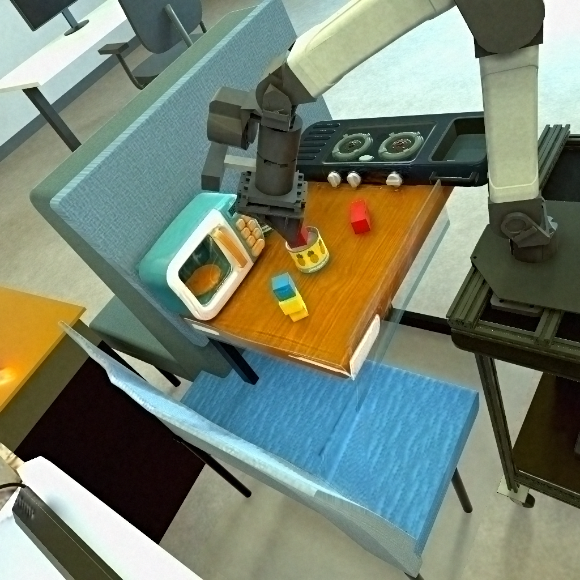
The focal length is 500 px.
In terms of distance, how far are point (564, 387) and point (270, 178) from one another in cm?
85.7

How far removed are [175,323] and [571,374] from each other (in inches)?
27.40

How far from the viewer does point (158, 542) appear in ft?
4.753

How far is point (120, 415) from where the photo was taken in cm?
128.9

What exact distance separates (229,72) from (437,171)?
1.494ft

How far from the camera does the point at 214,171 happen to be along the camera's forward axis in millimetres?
684

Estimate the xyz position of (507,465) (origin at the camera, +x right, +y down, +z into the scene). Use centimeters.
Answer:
(44.9, 36.3, 103.6)

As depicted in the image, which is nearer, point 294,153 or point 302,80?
point 302,80

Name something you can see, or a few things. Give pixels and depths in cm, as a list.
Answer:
- yellow block [294, 305]: 81.0 cm
- red rectangular block [356, 217]: 92.3 cm

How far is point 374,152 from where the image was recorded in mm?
1022

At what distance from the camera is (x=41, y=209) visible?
0.923m

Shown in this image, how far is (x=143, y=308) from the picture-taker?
3.548 ft

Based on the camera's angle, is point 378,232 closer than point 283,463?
No

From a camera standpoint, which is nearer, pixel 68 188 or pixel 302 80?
pixel 302 80

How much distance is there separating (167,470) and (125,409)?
266 mm

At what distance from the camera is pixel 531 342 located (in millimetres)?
668

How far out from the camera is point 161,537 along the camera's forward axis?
1457mm

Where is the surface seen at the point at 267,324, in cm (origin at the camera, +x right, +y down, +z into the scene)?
(-4.0, 6.1, 87.2)
